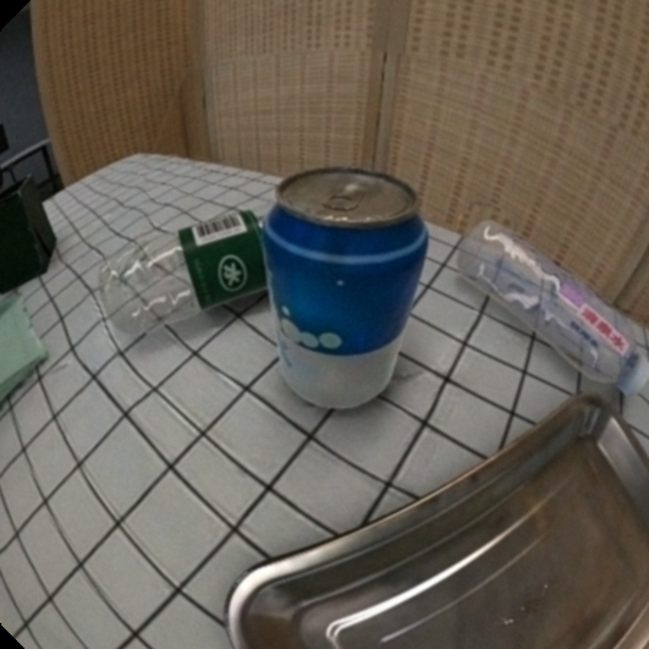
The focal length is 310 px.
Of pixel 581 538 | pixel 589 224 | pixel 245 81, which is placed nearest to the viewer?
pixel 581 538

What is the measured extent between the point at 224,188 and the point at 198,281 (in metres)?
0.27

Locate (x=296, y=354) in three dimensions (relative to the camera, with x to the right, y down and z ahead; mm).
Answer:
(-13, 13, 138)

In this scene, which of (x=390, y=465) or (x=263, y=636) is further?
(x=390, y=465)

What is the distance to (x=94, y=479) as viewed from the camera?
0.428 ft

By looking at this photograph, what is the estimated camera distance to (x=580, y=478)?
12.6 centimetres

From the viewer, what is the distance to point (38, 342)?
19.5cm

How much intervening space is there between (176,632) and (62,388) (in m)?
0.18

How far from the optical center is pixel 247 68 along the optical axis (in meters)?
0.56

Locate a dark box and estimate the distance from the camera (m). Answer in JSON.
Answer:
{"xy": [6, 258], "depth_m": 0.223}

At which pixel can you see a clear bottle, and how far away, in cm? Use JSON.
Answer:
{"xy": [531, 293], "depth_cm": 18.6}

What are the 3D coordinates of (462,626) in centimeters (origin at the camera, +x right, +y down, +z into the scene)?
(6.0, 13.9, 8.4)

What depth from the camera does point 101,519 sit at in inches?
4.54

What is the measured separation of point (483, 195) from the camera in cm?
44.4

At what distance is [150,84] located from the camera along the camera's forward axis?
0.62 meters

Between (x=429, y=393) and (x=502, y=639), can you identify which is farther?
(x=429, y=393)

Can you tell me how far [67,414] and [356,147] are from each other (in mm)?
586

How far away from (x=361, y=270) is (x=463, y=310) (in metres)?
0.16

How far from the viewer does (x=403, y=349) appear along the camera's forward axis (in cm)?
20.0
